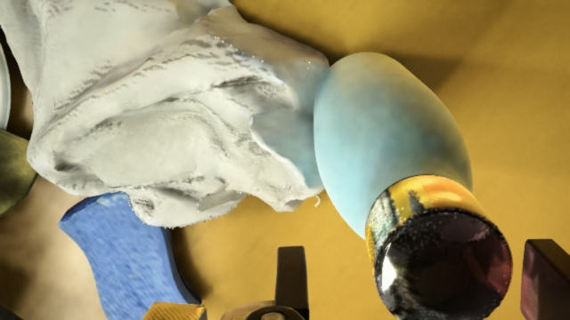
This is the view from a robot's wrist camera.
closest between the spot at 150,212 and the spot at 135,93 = the spot at 135,93
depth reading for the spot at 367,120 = 24.0 cm
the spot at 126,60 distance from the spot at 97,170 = 7.3 cm
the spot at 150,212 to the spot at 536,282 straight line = 28.8 cm
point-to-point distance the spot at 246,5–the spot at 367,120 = 19.5 cm
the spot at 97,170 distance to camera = 38.8 cm
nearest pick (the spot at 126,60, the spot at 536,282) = the spot at 536,282
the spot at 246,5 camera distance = 40.5 cm
